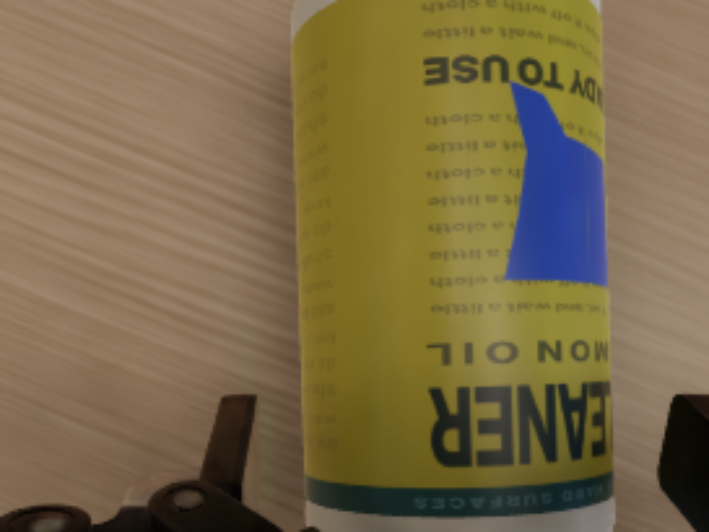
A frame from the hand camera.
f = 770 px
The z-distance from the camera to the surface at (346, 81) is 6.2 in.
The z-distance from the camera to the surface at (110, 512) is 8.0 in.
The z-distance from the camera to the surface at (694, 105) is 8.7 in.
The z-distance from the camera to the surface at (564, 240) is 5.9 in.
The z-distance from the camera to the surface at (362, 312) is 5.9 in.
